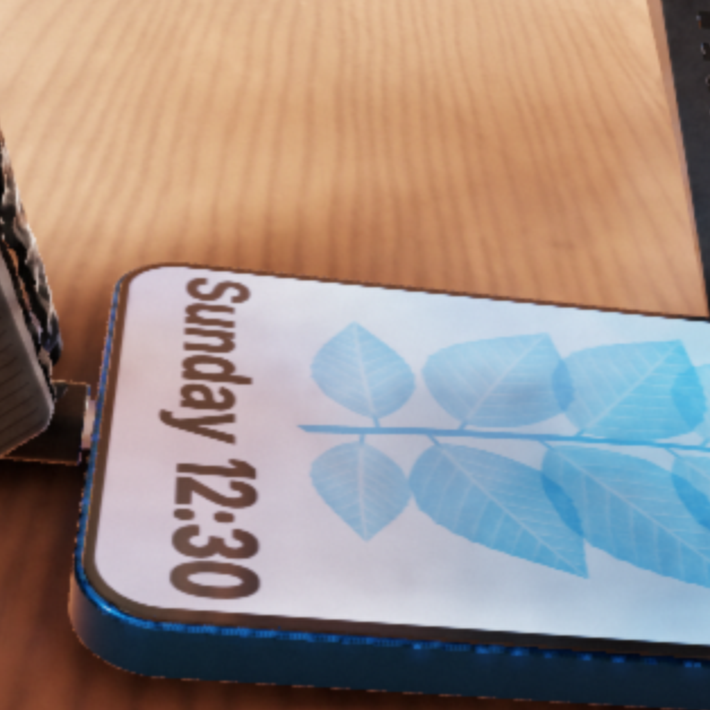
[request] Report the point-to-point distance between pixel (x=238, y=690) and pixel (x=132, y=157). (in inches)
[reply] 4.9
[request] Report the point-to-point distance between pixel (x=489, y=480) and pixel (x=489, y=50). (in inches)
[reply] 7.0
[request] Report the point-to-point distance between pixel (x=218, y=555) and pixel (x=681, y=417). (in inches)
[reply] 2.8
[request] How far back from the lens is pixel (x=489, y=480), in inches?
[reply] 6.6
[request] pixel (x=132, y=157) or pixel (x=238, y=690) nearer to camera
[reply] pixel (x=238, y=690)
